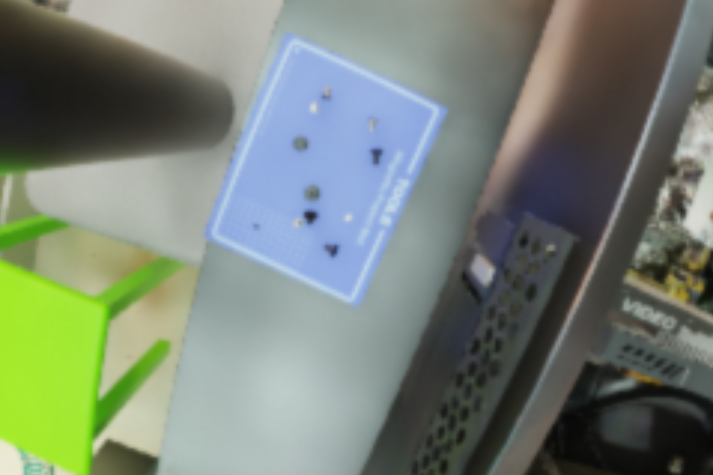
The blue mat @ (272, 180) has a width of 11.3cm.
